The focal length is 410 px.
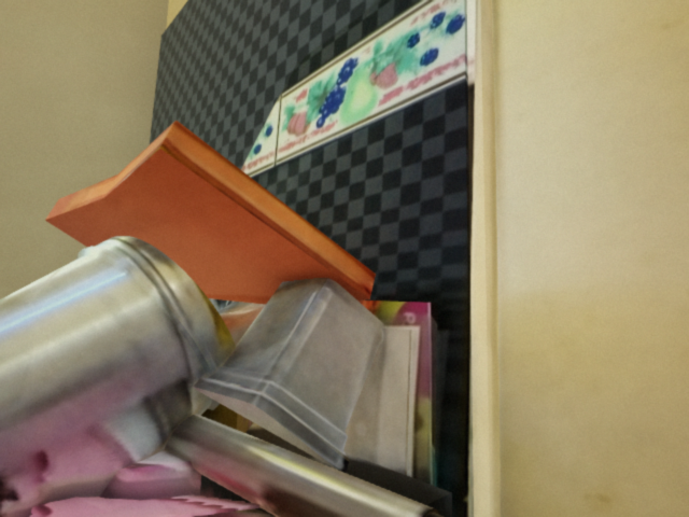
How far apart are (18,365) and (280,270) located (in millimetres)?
130

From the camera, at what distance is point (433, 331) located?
0.235 metres

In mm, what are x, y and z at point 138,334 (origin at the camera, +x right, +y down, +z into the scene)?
(-99, 36, 198)

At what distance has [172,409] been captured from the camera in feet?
0.686

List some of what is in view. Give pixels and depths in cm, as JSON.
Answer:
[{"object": "clear plastic box", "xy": [301, 371], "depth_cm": 20.5}, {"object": "booklet", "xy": [423, 352], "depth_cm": 23.3}]

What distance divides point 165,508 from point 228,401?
4.9 cm

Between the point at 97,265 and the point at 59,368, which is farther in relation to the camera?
the point at 97,265

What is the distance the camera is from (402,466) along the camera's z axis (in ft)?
0.743

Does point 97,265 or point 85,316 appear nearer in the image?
point 85,316

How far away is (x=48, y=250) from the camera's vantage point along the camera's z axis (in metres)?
0.610

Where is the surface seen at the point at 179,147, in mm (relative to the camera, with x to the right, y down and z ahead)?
(-77, -52, 191)

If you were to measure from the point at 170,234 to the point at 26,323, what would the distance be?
0.086 meters

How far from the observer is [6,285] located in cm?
57.4

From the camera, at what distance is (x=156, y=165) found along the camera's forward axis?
0.195m

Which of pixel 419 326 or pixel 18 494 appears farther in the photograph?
pixel 419 326

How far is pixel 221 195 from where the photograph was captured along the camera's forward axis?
0.202 m

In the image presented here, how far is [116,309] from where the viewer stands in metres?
0.198

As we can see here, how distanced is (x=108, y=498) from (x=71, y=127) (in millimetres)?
638
